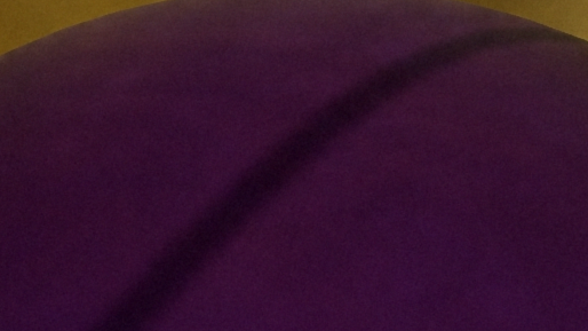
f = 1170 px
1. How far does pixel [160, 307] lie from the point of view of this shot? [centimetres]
6.7cm
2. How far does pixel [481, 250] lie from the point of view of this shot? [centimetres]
6.9cm
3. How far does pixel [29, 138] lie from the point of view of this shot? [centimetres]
8.0cm
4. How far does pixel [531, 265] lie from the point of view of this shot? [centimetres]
6.9cm
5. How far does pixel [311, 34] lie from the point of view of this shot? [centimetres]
8.6cm
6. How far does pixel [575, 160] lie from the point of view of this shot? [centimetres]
7.6cm
